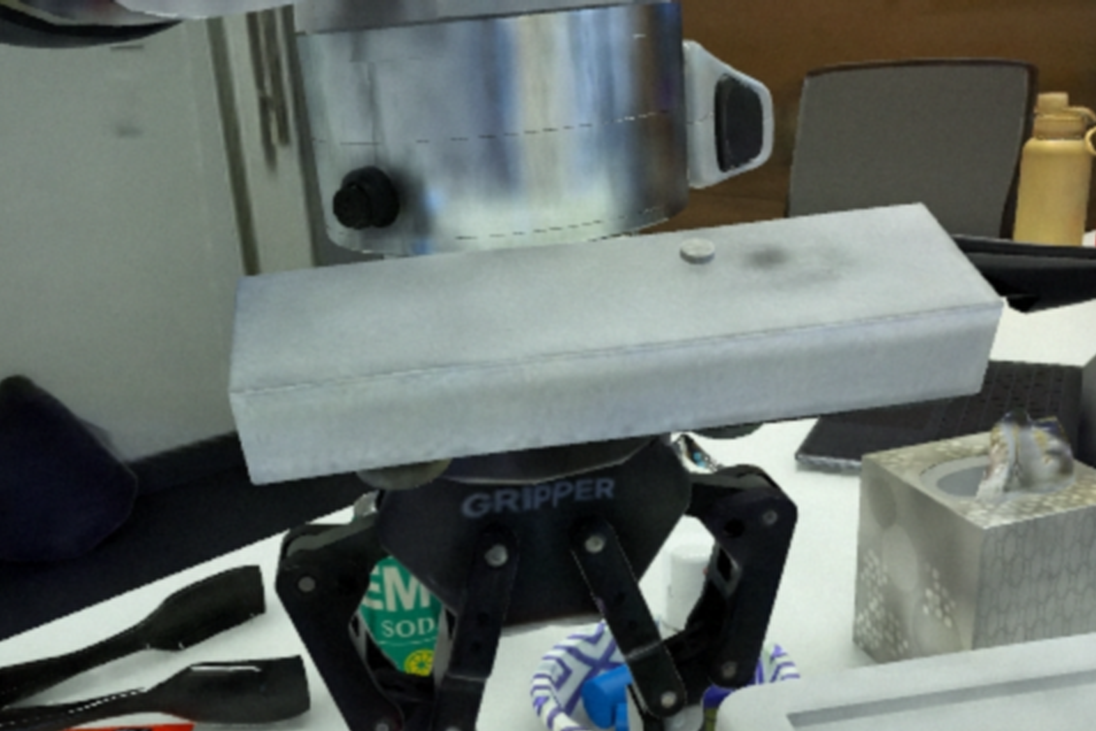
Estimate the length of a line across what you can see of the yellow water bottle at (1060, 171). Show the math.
Actual size ≈ 9.1 cm
Edge pixels: (1020, 161), (1089, 179)
Size in the image = √((1089 − 1020)² + (179 − 161)²) = 71 px
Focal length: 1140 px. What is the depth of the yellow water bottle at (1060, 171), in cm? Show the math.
Depth = focal length × actual size / size in the image = 1140 × 9.1 / 71 = 146.1 cm
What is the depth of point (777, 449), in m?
1.066
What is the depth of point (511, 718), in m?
0.676
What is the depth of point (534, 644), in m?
0.754
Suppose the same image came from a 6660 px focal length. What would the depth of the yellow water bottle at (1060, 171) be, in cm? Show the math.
Depth = focal length × actual size / size in the image = 6660 × 9.1 / 71 = 853.6 cm
